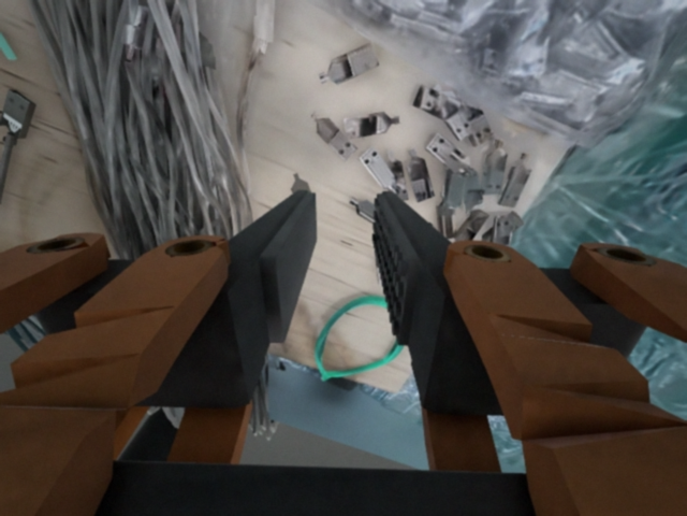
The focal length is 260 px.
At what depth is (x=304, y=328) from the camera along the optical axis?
0.24 meters

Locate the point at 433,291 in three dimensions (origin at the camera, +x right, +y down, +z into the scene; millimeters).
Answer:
(14, 5, 40)

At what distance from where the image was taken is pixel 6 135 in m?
0.17

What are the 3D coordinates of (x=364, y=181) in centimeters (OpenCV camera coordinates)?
(1.5, -5.4, 18.7)

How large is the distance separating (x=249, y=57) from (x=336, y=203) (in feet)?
0.33

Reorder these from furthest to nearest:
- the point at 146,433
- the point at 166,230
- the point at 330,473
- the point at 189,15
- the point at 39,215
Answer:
the point at 146,433 > the point at 39,215 > the point at 166,230 > the point at 189,15 > the point at 330,473

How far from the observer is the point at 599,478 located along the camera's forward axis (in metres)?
0.01

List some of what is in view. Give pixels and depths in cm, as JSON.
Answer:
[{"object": "grey cable plug", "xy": [19, 106], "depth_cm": 16.7}, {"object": "plug shell", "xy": [468, 109], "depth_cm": 16.0}, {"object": "green ring", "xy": [393, 350], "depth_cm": 24.0}]

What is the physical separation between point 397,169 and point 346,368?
18.9 cm

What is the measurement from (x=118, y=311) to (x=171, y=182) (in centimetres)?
17.5

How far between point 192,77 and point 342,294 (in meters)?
0.17

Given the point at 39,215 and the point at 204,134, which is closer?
the point at 204,134

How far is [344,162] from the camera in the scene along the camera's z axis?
182 mm

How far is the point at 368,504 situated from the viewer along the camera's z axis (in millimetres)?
15

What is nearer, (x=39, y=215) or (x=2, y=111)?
(x=2, y=111)

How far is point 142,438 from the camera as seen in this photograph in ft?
1.56

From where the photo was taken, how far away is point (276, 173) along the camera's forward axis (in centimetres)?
18.6

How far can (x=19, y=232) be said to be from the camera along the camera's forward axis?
0.681 ft
